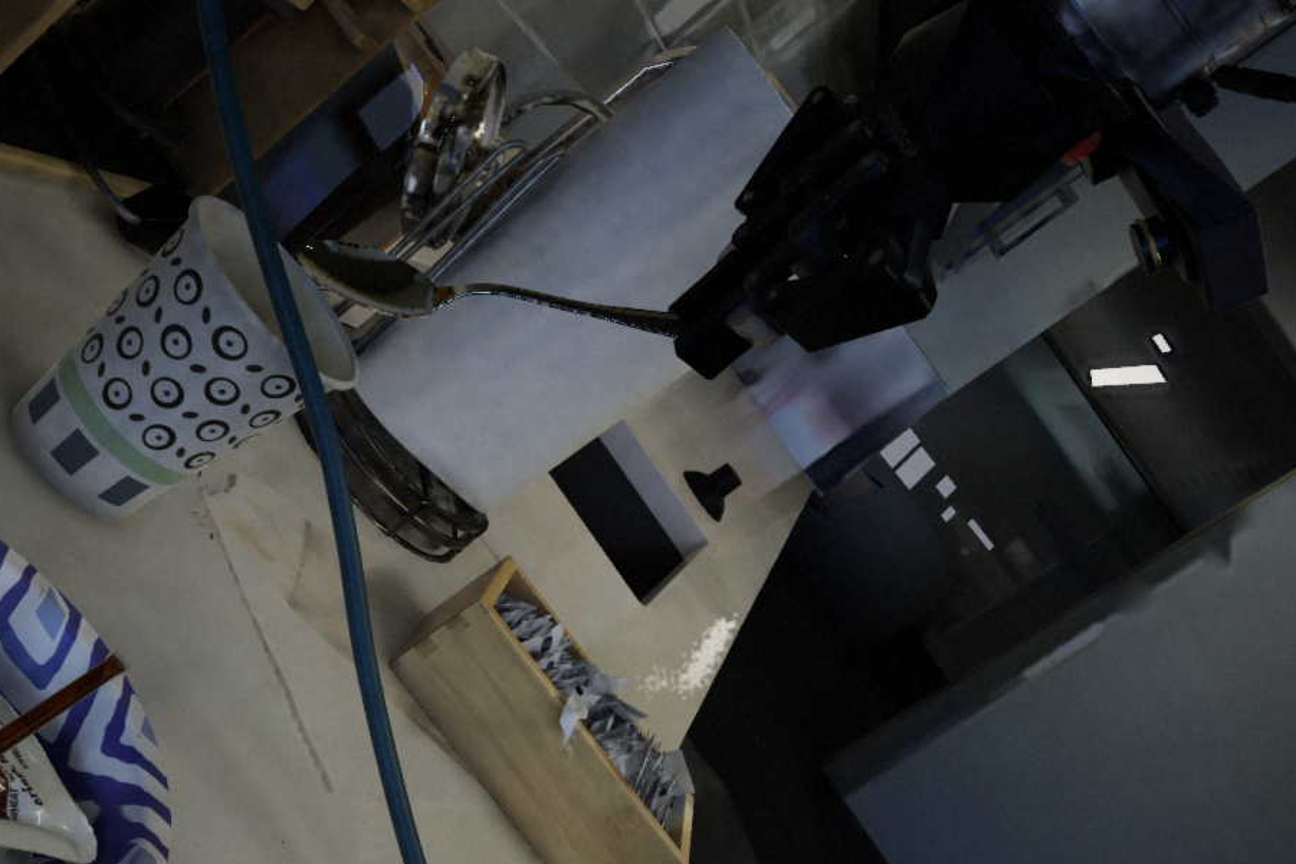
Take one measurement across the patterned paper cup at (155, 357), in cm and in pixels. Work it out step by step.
True size ≈ 7.0 cm
Edge pixels: (102, 312), (251, 439)
Size in pixels = √((251 − 102)² + (439 − 312)²) = 196 px
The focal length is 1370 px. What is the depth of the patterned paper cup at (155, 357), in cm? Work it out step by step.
Distance = focal length × true size ÷ size in pixels = 1370 × 7.0 ÷ 196 = 48.9 cm
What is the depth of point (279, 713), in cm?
56.6
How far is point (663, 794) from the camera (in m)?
0.746
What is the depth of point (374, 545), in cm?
76.2
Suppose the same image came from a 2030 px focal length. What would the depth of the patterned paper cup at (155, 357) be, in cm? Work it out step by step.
Distance = focal length × true size ÷ size in pixels = 2030 × 7.0 ÷ 196 = 72.5 cm
